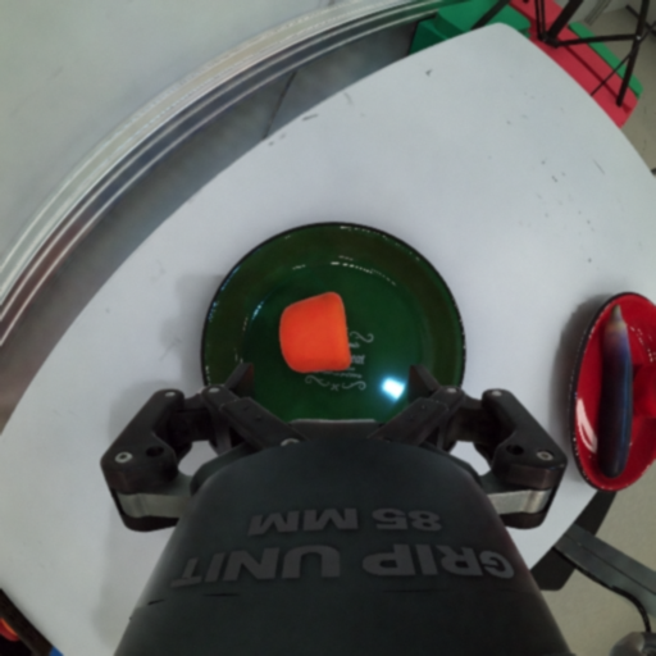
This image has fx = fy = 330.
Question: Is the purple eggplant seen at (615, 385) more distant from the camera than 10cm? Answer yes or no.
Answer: Yes

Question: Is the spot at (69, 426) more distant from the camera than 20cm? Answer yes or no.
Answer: Yes

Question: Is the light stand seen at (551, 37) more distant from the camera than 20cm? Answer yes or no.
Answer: Yes

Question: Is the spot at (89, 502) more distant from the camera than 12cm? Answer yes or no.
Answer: Yes

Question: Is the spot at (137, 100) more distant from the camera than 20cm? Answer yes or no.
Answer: Yes

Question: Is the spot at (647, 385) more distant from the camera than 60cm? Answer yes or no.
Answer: No

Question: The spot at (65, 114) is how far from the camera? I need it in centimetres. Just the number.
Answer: 24.5

